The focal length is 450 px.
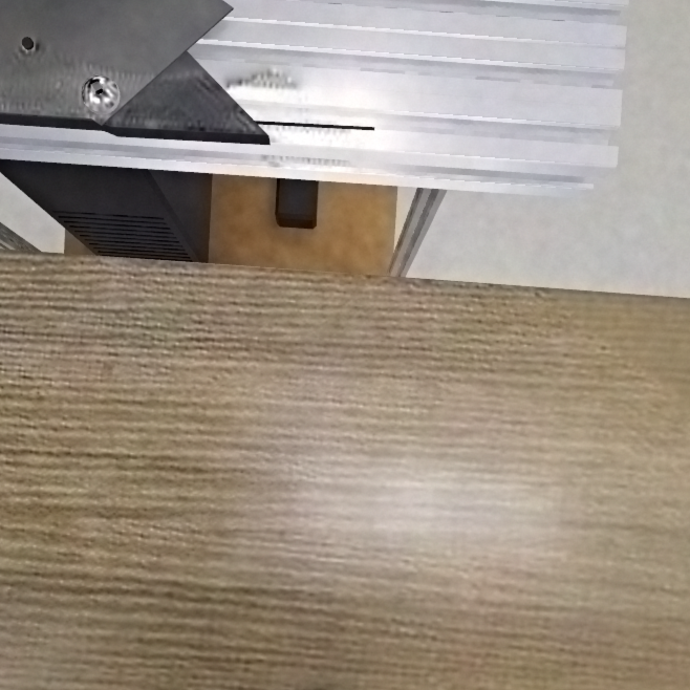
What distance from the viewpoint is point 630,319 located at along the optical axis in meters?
0.163

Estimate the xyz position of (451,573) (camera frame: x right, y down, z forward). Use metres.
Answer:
(0.036, 0.079, 0.139)

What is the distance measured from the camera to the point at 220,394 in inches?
5.89

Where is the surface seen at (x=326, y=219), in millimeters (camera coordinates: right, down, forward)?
(-31, -165, 765)

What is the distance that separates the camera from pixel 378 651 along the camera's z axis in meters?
0.131

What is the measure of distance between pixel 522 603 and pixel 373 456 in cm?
7.2

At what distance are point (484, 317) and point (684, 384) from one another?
0.234 feet

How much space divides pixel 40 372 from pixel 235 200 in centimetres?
65.3

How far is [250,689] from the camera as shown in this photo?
0.125m

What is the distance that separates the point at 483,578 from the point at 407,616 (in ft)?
0.095

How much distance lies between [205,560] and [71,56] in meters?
0.164

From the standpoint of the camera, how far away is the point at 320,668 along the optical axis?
5.05 inches

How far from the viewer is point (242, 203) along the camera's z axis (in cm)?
76.4

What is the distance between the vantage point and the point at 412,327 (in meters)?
0.159

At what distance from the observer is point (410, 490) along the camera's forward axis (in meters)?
0.145

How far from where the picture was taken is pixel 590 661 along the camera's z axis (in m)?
0.133

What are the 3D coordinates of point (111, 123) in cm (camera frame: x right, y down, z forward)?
(-7.4, -6.4, 16.4)

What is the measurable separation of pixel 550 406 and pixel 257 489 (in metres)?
0.102
